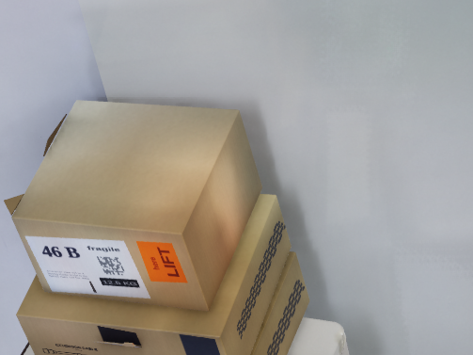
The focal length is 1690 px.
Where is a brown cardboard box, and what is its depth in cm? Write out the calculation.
Pixel: (114, 196)
Opposite edges: (27, 187), (250, 213)
Apparent size = √((250 − 27)² + (213 − 187)²) = 225 px
Physical size ≈ 31.7 cm
Depth = focal length × physical size / apparent size = 1690 × 31.7 / 225 = 238.1 cm
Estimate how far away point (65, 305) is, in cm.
237.7
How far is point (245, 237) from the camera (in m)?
2.376
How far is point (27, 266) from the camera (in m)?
2.780
